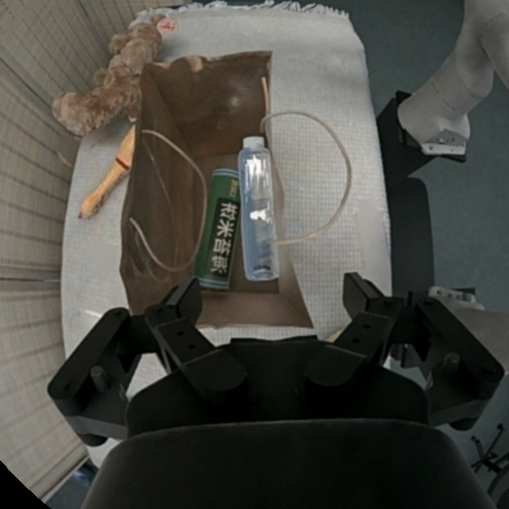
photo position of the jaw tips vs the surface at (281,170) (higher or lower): lower
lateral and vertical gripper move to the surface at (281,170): 2.5 cm to the right, 7.8 cm up
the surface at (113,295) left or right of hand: left
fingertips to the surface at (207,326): 7.2 cm
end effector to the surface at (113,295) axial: 26.4 cm
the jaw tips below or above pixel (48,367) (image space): above
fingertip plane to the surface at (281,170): 37.0 cm
